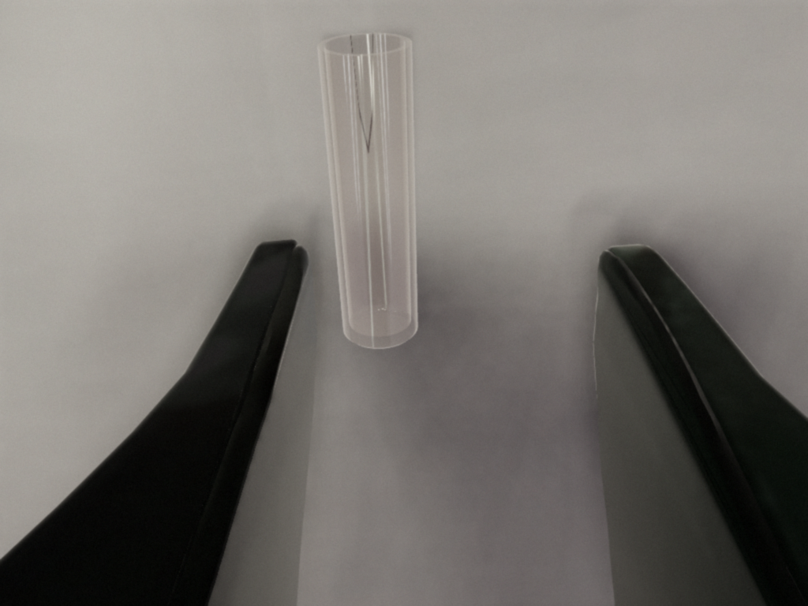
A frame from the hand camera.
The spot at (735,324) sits 2 inches from the gripper's fingertips.
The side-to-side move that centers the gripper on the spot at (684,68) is 1 inch right.
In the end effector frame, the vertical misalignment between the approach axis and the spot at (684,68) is 1 inch up.
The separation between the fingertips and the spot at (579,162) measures 1 inch.
